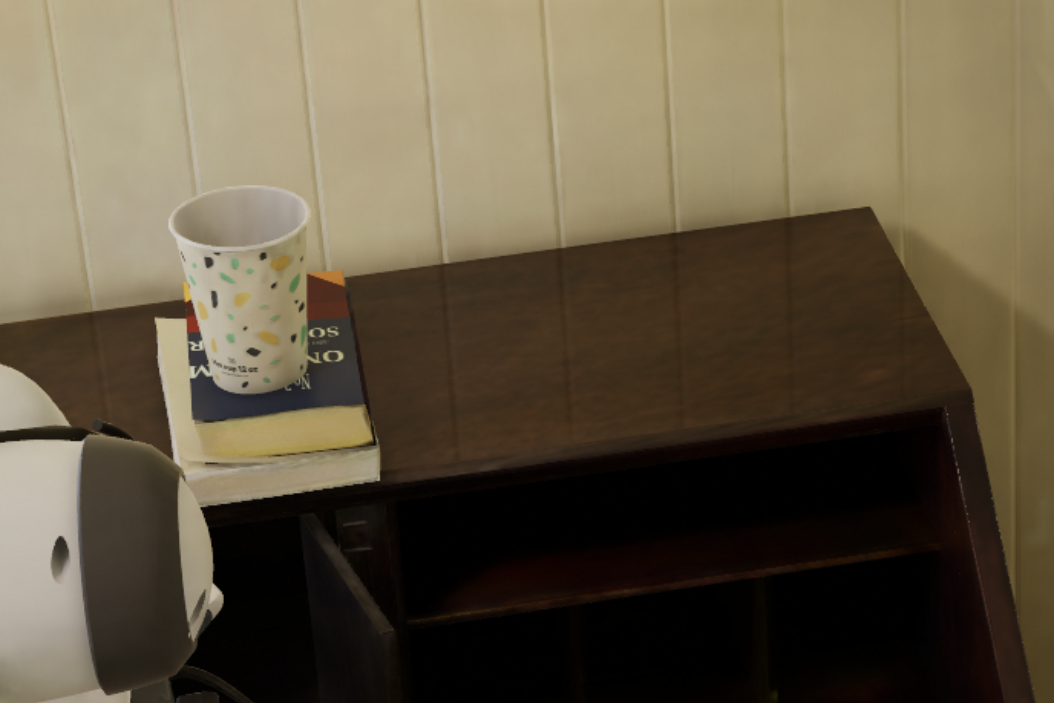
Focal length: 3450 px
Can I get the width of the paper cup? [metres]
around 0.07 m

What's the physical length of the paper cup? [metres]
around 0.13 m

how far apart the paper cup at 262,345 and the small cabinet door at 354,657
[metres]
around 0.20 m

